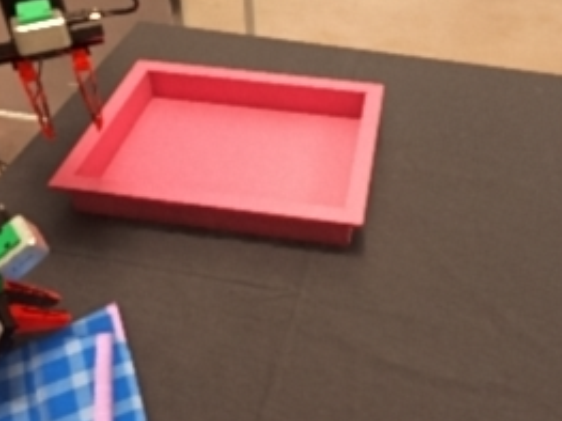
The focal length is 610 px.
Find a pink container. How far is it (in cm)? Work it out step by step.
Location: (259, 137)
Opposite edges: (89, 130), (370, 166)
Size in pixels = sqrt((370 - 89)^2 + (166 - 130)^2) = 283 px
Actual size: about 37.8 cm
Depth = focal length * actual size / size in pixels = 610 * 37.8 / 283 = 81.5 cm
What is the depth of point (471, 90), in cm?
100.3
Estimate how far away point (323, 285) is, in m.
0.699
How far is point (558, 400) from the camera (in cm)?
59.9
